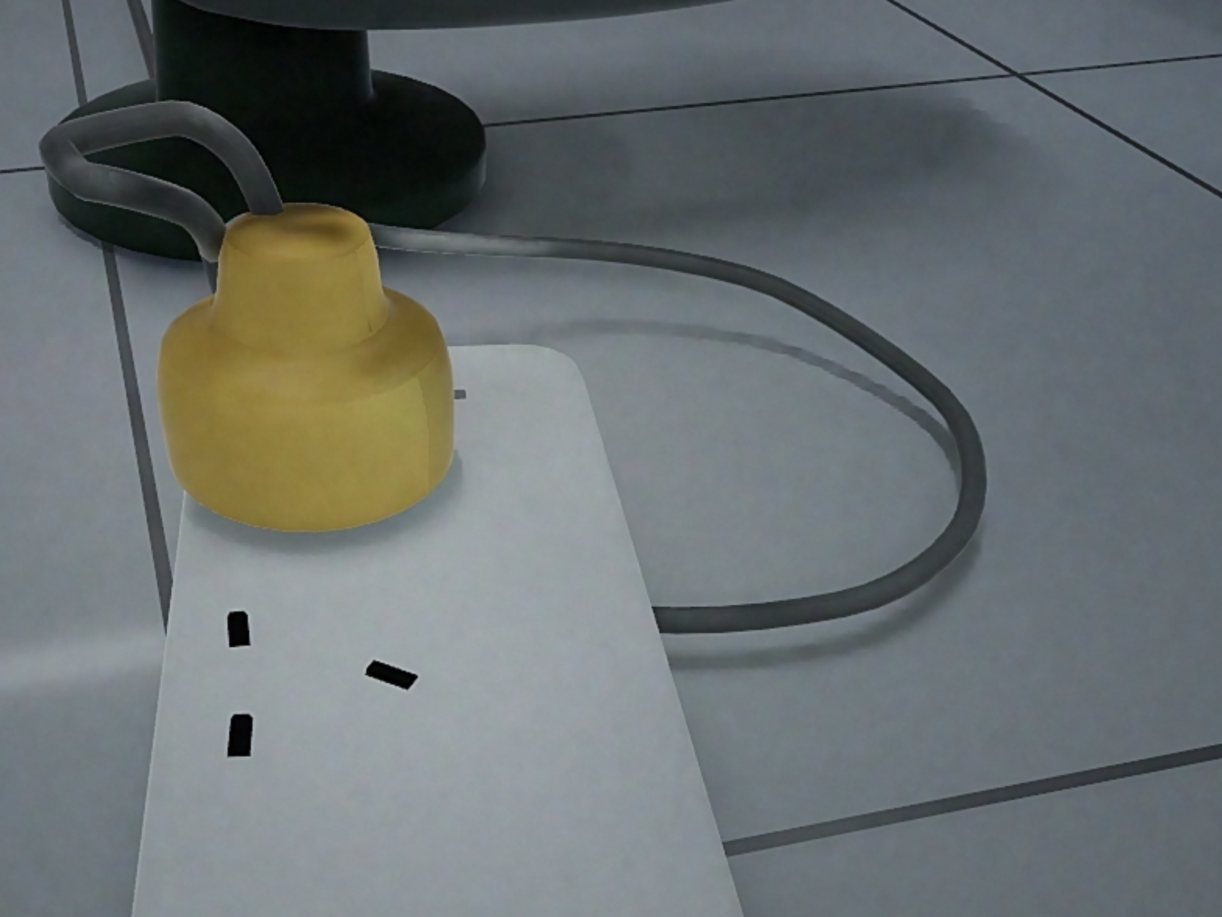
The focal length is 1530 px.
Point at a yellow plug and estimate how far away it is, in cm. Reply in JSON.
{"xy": [298, 303], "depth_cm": 21.1}
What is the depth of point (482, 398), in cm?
25.9
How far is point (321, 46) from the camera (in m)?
0.395
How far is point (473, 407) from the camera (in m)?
0.257
